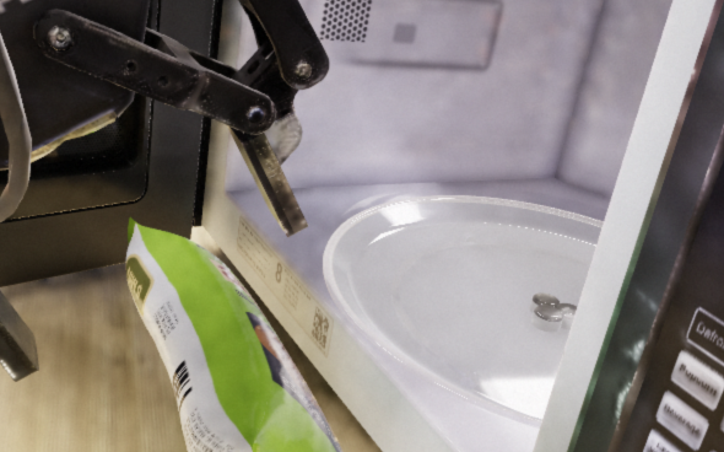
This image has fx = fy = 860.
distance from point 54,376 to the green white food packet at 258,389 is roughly 19.6cm
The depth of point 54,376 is 39.8cm.
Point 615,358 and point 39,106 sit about 15.9cm from each other.
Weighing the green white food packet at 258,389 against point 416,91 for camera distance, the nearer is the green white food packet at 258,389.
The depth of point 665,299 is 18.8cm.
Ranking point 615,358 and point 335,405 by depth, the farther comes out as point 335,405.
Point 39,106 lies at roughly 22.8cm from the camera.
